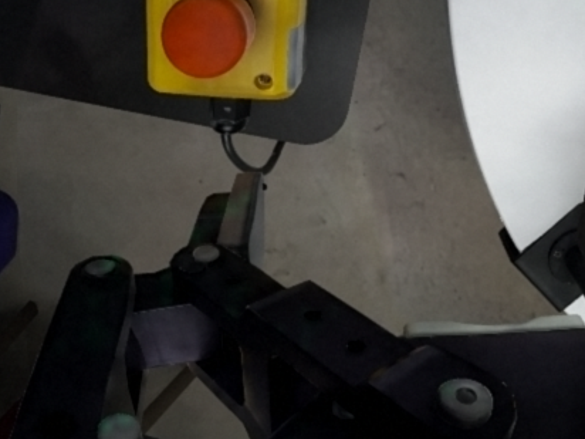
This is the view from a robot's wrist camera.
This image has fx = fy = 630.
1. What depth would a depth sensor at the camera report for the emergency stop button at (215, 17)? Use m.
0.25
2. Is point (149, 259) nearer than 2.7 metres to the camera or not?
yes
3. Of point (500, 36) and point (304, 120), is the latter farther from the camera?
no
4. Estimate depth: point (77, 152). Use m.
1.31
